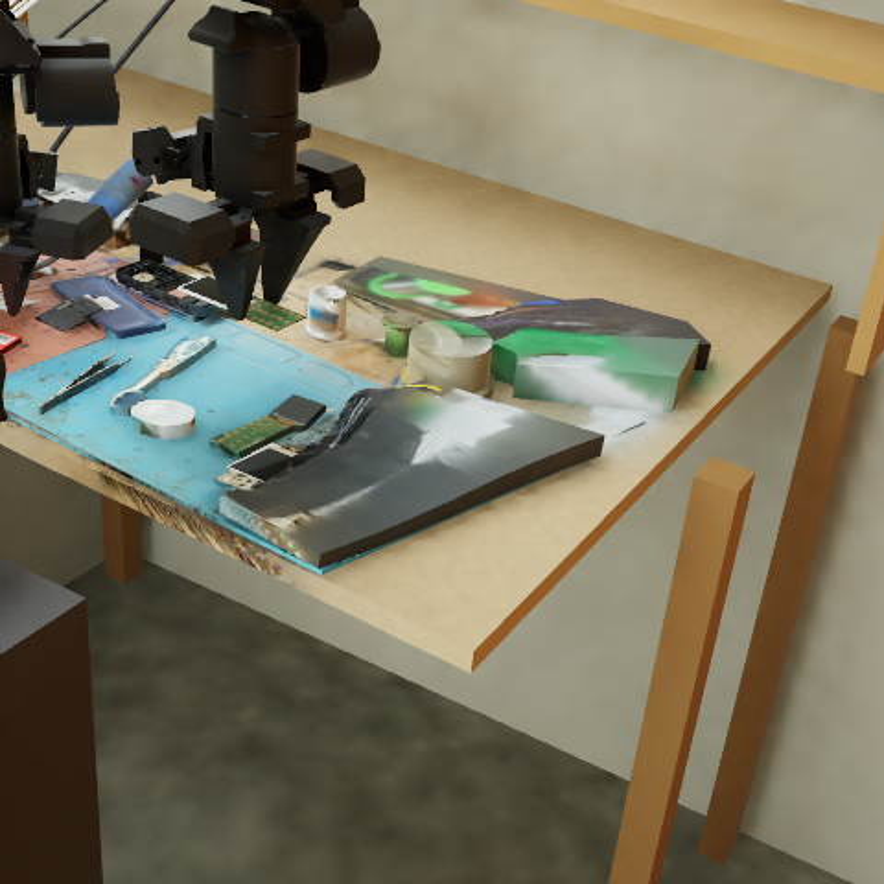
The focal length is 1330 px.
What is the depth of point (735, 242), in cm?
148.9
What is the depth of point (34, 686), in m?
0.813
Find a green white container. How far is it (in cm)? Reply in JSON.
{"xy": [544, 363], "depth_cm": 111.9}
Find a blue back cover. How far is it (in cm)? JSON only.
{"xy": [137, 321], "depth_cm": 113.1}
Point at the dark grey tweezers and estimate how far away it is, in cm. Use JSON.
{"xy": [70, 391], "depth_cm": 101.9}
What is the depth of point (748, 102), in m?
1.419
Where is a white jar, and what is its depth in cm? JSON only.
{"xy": [330, 312], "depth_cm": 115.9}
